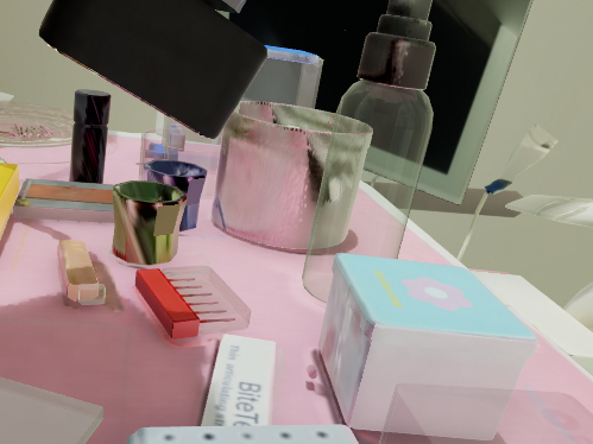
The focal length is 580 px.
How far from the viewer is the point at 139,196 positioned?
0.251 m

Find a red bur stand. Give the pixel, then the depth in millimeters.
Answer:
(188,293), 206 millimeters

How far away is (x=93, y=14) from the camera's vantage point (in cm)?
10.6

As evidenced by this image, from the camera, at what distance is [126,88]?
0.113 m

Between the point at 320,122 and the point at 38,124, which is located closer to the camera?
the point at 320,122

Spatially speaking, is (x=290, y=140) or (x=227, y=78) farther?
(x=290, y=140)

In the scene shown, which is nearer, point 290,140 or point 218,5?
point 218,5

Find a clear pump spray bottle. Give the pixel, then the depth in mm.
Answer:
[374,150], 210 mm

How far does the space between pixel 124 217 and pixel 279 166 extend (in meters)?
0.076

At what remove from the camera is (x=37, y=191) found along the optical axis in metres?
0.277

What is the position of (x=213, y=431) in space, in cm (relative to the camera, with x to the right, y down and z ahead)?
(-1.8, 4.6, 12.6)

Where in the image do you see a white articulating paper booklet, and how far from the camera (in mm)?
[241, 357], 182 mm

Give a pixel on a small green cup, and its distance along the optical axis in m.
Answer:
(156, 223), 0.230 m

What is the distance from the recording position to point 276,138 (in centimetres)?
26.5

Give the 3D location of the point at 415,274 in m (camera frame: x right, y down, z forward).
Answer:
(0.037, 0.016, 0.184)

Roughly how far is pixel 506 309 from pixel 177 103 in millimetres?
111

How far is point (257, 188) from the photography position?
0.274 meters

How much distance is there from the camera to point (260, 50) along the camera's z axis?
4.76 inches

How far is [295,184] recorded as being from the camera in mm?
271

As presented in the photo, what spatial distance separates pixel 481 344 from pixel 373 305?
0.029 m

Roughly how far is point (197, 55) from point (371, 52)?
108 millimetres
